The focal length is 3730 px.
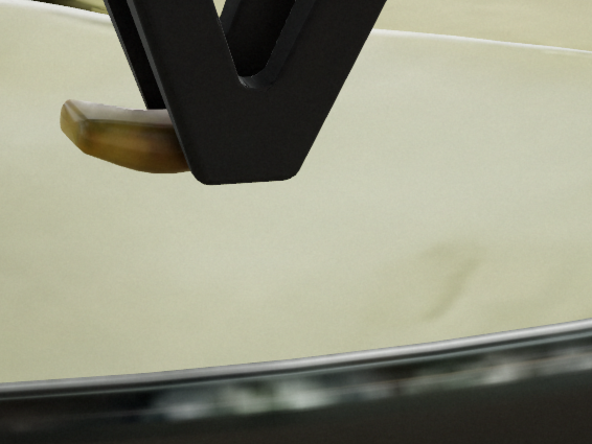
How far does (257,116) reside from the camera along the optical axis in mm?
506

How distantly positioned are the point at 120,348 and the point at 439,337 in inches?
1.85

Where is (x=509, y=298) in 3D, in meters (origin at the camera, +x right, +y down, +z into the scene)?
(0.032, 0.011, 0.559)

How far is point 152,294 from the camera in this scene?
56.9 centimetres

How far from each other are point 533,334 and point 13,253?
0.131 m

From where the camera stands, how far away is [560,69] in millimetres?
656

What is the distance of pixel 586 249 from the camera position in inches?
22.60

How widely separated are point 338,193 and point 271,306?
0.049 m

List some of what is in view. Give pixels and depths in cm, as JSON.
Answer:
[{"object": "cooked meat slice", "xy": [130, 146], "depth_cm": 50.9}]

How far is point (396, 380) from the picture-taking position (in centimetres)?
48.0

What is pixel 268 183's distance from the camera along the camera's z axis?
0.613 m

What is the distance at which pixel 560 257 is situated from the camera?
0.572m

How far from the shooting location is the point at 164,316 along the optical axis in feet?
1.840

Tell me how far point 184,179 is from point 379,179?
0.108ft

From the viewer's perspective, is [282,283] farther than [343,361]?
Yes

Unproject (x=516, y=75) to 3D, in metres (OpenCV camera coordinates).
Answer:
(0.039, -0.026, 0.655)

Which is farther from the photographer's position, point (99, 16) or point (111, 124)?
point (99, 16)

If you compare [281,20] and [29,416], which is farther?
[281,20]
